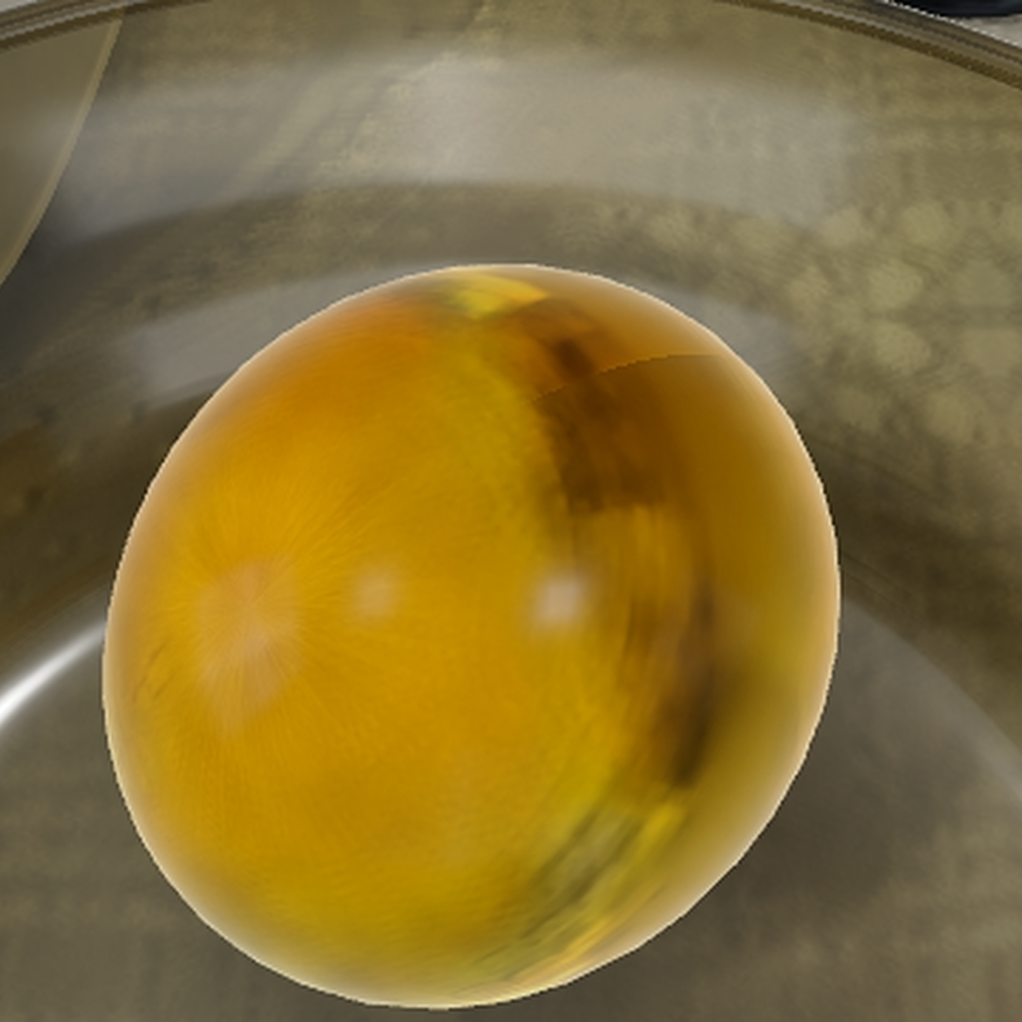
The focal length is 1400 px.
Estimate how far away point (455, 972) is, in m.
0.13
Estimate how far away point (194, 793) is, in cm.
12.7
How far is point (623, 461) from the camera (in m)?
0.12
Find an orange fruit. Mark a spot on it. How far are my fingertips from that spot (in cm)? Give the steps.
Where the fingertips would meet: at (428, 847), depth ≈ 10.3 cm
Orange fruit: at (546, 660), depth ≈ 11.7 cm
Ahead = object depth − fingertip depth = 11.7 − 10.3 = 1.4 cm
Right of the fingertips ≈ 0.9 cm
Down from the fingertips ≈ -1.2 cm
Straight-line distance = √(ahead² + right² + down²) = √(1.4² + 0.9² + (-1.2)²) = 2.1 cm
